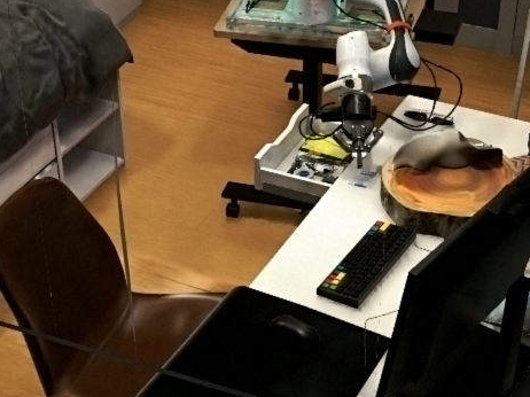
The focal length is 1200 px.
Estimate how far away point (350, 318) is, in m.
2.602
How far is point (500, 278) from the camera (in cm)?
234.5
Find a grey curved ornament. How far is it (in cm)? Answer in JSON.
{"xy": [454, 152], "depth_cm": 292.6}
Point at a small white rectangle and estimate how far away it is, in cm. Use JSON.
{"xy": [366, 180], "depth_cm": 302.9}
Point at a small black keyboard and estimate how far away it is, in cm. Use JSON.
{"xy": [368, 271], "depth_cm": 269.4}
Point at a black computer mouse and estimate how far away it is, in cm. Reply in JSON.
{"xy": [291, 328], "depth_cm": 252.4}
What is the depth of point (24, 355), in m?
3.667
